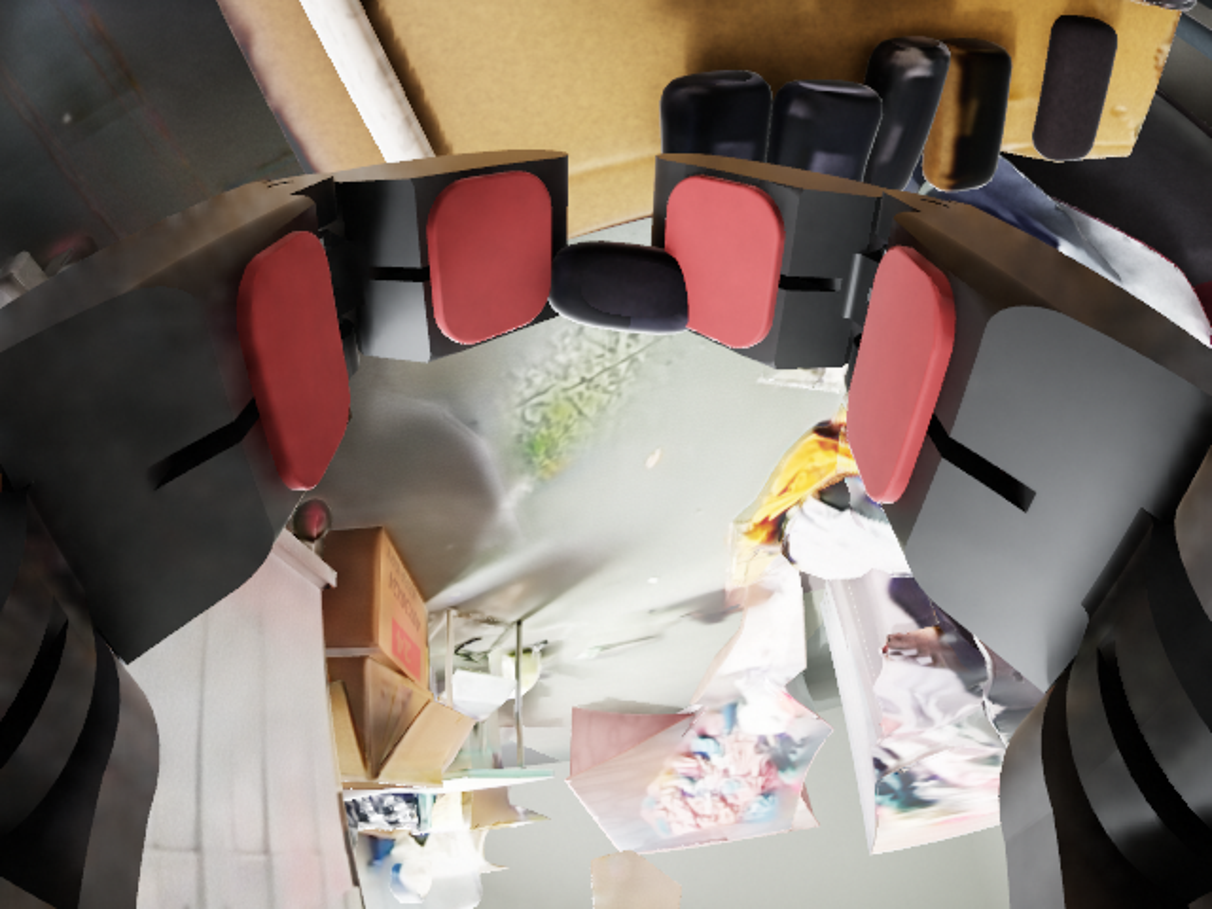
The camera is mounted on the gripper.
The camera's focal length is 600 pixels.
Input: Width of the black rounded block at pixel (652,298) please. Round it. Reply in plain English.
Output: Just about 2 centimetres.
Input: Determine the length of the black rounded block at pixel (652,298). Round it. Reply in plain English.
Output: close to 3 centimetres
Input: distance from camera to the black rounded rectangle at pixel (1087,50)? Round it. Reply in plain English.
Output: Close to 16 centimetres.
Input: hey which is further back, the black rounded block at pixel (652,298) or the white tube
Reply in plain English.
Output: The more distant is the white tube.
